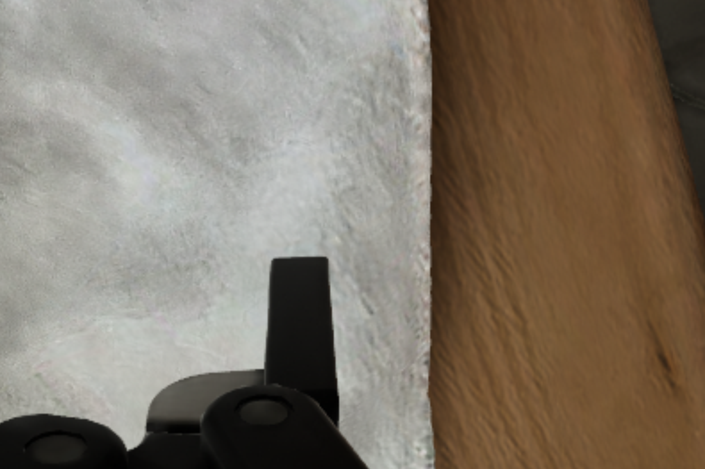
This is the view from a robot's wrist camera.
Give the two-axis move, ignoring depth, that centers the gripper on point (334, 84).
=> 2.1 centimetres to the left / 0.4 centimetres up
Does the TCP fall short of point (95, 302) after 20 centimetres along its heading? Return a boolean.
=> false
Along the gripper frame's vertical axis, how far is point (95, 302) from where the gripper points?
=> 4.4 centimetres down
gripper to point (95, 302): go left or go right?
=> left
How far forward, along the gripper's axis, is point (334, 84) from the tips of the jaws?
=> 9.7 centimetres
